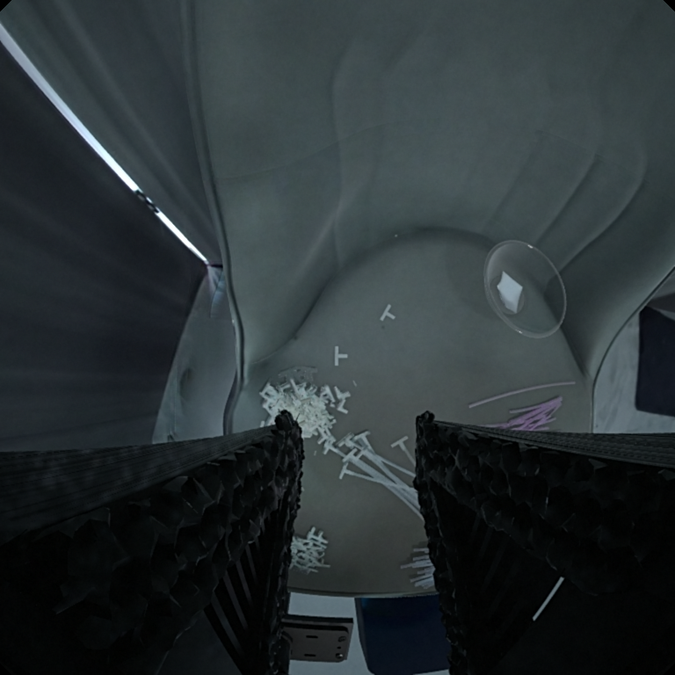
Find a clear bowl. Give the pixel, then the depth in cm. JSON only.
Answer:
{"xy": [538, 315], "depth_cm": 31.8}

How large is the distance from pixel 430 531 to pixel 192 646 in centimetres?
5.9

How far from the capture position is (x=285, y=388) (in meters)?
0.306

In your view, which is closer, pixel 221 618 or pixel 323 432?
pixel 221 618

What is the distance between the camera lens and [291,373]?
0.308 m

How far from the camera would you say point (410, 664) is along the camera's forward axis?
36.2 cm

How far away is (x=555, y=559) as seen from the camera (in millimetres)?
22

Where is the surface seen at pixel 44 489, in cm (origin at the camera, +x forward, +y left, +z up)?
(1.3, 1.8, -0.9)

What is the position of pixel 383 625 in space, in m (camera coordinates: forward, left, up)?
(0.374, -0.075, -0.467)

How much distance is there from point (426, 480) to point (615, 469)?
5.3 centimetres

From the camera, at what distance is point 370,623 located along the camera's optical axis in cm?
37.4

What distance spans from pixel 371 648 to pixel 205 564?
616mm

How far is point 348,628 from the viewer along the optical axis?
28.4 centimetres

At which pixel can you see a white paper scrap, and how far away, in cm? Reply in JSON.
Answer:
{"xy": [509, 299], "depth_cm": 33.5}

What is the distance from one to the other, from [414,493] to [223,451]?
31.0 centimetres

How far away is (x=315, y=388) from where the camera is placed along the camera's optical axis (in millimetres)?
300

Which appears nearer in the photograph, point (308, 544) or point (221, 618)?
point (221, 618)

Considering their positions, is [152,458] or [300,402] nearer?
[152,458]

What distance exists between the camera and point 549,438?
0.035 meters
